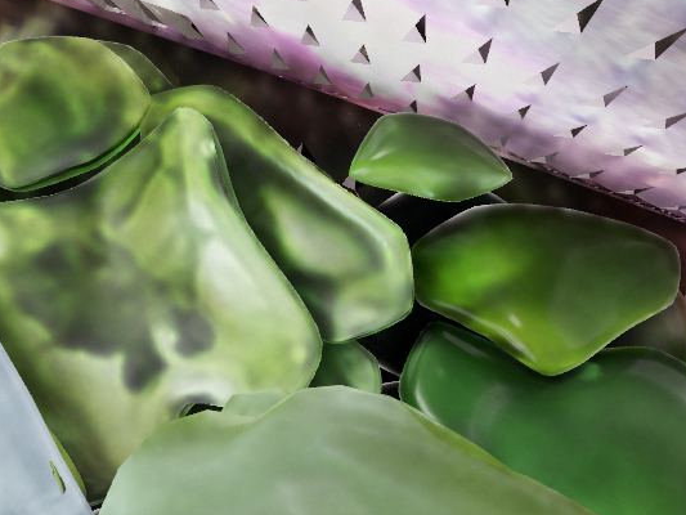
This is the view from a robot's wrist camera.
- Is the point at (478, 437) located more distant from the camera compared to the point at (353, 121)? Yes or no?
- no
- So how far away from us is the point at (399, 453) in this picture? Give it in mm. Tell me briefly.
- Around 74 millimeters.
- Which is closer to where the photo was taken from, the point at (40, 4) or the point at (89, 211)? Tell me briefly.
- The nearer one is the point at (89, 211).
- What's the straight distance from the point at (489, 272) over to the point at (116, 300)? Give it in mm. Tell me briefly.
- Straight line: 111 millimeters.
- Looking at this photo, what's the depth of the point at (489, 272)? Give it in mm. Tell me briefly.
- 244 millimeters, roughly.
